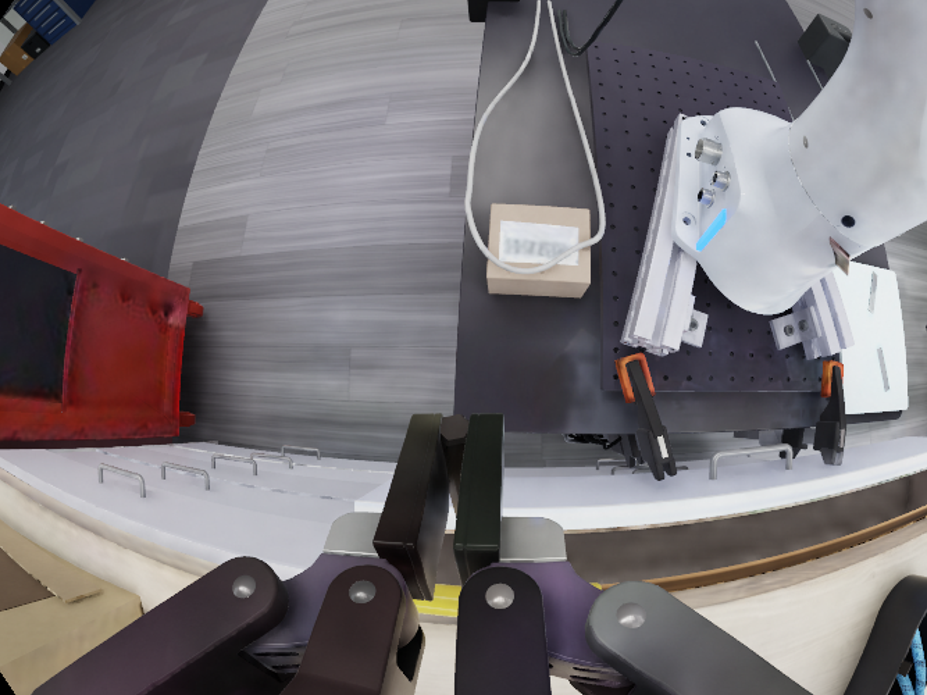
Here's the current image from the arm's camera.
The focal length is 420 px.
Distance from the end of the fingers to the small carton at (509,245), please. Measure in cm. Something like 28.7 centimeters.
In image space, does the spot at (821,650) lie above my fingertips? No.
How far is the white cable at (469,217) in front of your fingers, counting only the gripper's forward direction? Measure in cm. I'd say 29.8 centimeters.
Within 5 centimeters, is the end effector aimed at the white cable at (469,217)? yes
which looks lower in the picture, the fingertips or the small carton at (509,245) The fingertips are lower in the picture.
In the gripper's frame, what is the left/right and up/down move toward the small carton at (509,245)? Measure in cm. Move 1.2 centimeters to the right and 3.1 centimeters down.
